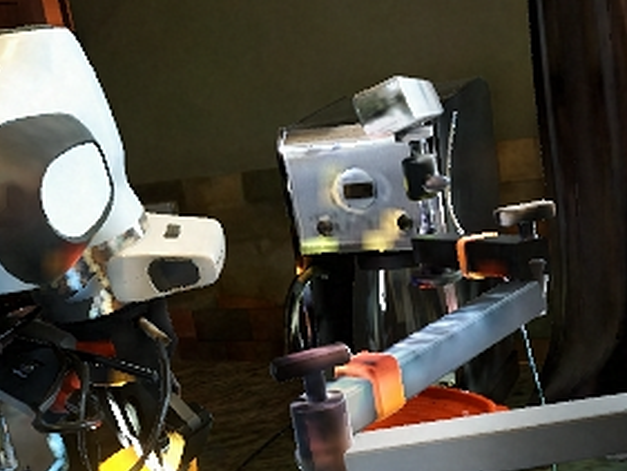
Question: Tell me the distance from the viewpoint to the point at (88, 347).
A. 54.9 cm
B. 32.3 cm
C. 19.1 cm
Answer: A. 54.9 cm

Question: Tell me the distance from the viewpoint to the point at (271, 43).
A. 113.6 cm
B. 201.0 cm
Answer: A. 113.6 cm

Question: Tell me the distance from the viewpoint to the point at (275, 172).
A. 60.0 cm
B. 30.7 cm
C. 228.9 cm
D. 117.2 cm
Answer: D. 117.2 cm

